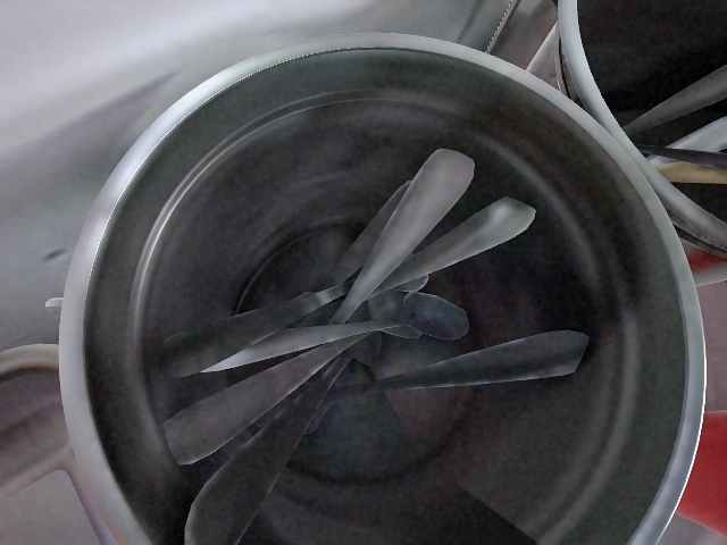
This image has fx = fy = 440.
Straight-line distance, the surface at (571, 296) to the surface at (135, 344): 14.1 cm.
In this image, the depth of the cutlery at (448, 168) is roughly 16.4 cm.
The distance between the lens and the surface at (475, 273) is 22.3 cm.
The surface at (329, 183) is at a depth of 19.3 cm.
Along the camera's viewing axis, the surface at (571, 296) is 15.6 cm out.
The photo places the surface at (151, 286) at a depth of 12.4 cm.
In this photo, of the surface at (533, 223) and the surface at (135, 344), the more distant one is the surface at (533, 223).
The distance from the camera to the surface at (511, 462) comes out to 15.9 cm.
